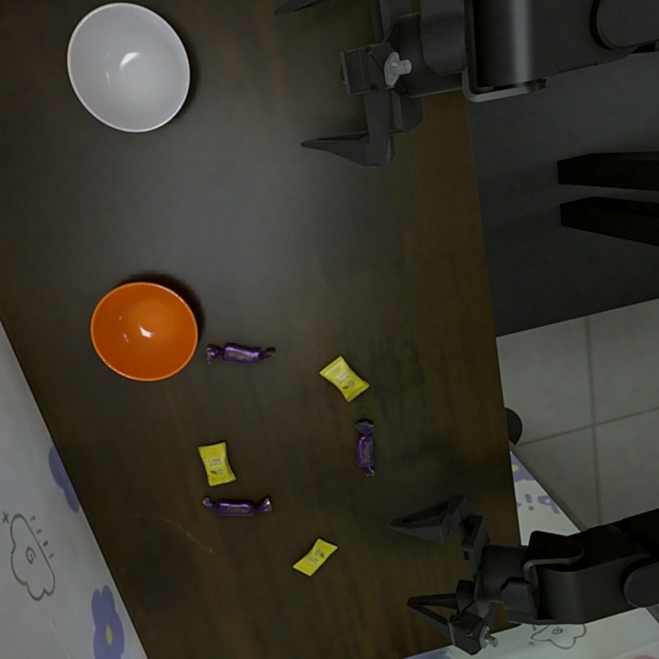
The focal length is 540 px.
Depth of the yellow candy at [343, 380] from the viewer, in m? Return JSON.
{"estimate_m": 0.705}
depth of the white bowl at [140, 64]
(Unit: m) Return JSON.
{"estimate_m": 0.571}
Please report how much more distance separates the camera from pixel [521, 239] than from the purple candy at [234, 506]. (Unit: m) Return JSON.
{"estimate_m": 0.474}
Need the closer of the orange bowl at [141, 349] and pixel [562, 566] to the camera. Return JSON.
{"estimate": "pixel [562, 566]"}
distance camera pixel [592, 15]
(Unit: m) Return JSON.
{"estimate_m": 0.353}
